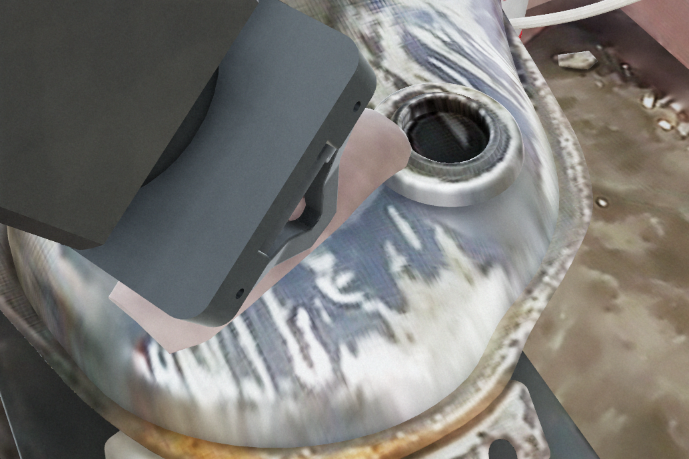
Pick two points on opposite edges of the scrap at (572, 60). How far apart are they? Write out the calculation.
Physical size ~ 4.0 cm
Endpoints: (558, 60), (597, 60)
Size in pixels = 597 - 558 = 39 px
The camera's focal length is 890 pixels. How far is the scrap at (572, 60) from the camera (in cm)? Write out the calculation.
Depth = focal length * physical size / size in pixels = 890 * 4.0 / 39 = 91.3 cm
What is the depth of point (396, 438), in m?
0.336
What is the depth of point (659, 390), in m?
0.644
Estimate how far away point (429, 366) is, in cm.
33.7
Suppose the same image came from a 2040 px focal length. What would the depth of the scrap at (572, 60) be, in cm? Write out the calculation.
Depth = focal length * physical size / size in pixels = 2040 * 4.0 / 39 = 209.2 cm
